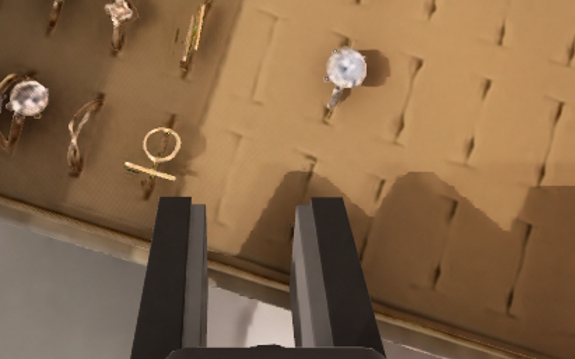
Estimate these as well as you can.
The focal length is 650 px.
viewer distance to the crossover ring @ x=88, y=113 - 0.165 m
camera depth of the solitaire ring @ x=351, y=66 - 0.166 m
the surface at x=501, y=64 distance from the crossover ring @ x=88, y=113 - 0.111 m
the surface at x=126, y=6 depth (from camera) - 0.165 m
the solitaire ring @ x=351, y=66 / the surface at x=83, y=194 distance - 0.078 m
